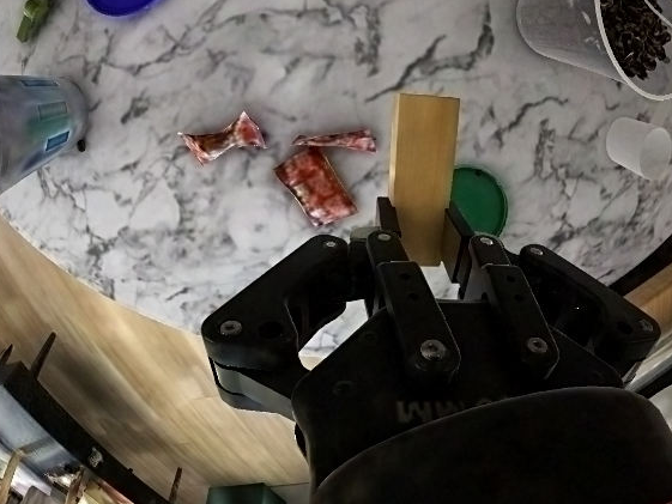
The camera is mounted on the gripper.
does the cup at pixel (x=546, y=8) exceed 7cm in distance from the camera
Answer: Yes.
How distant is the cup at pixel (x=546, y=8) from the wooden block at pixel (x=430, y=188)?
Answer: Roughly 15.6cm.
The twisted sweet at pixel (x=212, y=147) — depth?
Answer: Roughly 24.8cm.
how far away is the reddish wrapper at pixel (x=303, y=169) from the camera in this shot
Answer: Roughly 27.1cm.
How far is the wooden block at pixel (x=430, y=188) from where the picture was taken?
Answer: Roughly 15.1cm.
